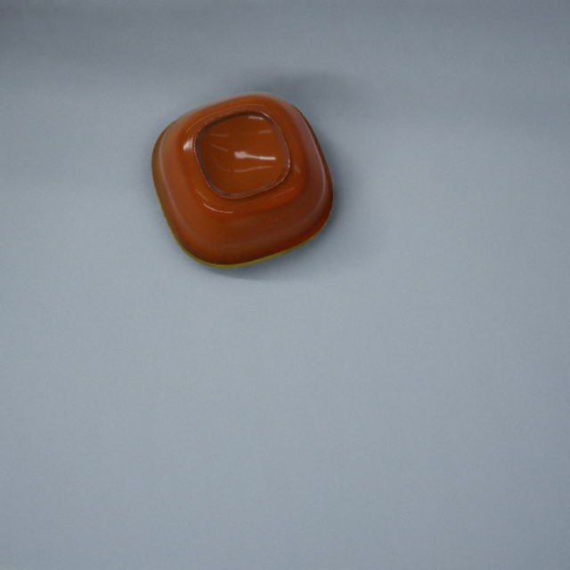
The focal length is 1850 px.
What's the camera's distance to the small orange dish at pixel (215,180), in cm? Number only. Answer: 100.2
Report the depth value at the spot at (370,505). (Unit: cm) Number only. Answer: 99.8
What distance is the spot at (111,546) from the camera at, in cm? Number only. Answer: 98.9
How long would a straight line from the small orange dish at pixel (215,180) to the spot at (313,441) be, in cm? Number only. Answer: 15.2
How far is the spot at (336,387) from me, looking through this camera, in cm? Number only. Answer: 101.7
